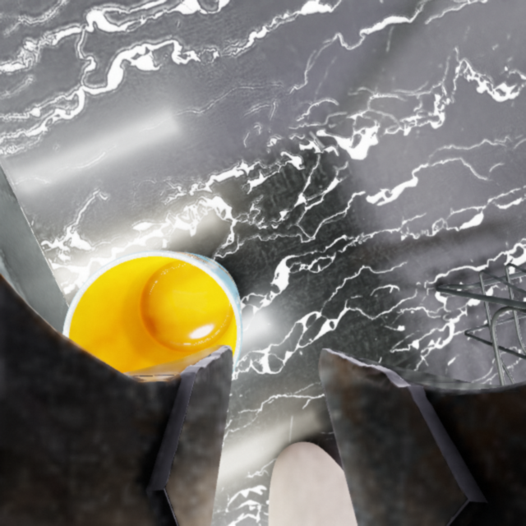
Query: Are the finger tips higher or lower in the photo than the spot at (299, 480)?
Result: In the photo, the finger tips appear higher than the spot at (299, 480).
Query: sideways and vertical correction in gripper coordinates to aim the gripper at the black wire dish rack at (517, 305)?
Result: The gripper should go 15.6 centimeters to the right and 3.8 centimeters down.
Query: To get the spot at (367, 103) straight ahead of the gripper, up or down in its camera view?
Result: Needs to go up.
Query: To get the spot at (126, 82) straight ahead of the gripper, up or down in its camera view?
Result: Needs to go up.
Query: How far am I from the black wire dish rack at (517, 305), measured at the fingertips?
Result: Approximately 17.4 centimeters.
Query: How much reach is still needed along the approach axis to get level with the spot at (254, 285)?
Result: The spot at (254, 285) is 13.6 centimeters ahead.
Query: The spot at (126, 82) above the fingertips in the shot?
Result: Yes.
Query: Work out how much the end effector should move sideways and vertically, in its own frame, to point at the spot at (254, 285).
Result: The sideways and vertical offset from the gripper's axis to the spot at (254, 285) is 1.3 centimeters to the left and 7.2 centimeters down.
